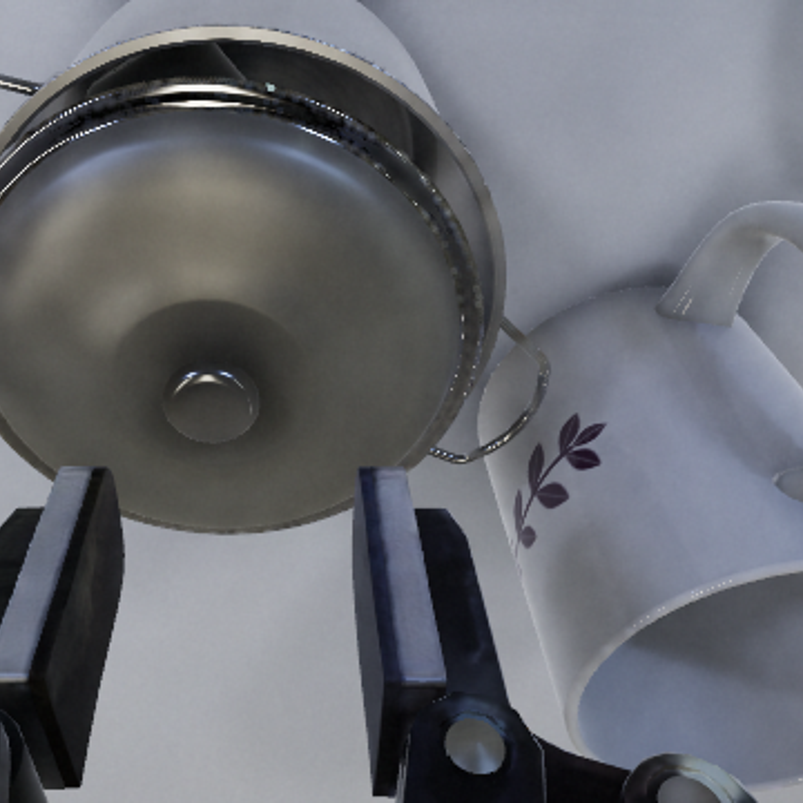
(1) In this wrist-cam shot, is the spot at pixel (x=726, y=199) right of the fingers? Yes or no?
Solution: yes
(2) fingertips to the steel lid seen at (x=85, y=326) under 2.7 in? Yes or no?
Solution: yes
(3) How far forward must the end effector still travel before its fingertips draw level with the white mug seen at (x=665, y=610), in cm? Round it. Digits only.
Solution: 1
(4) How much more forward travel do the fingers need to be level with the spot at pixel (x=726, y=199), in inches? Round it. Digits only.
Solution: 4
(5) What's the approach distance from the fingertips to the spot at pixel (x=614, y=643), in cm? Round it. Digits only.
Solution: 1
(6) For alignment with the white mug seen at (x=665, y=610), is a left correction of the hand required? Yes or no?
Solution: no
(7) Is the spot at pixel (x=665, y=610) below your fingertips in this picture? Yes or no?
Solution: yes
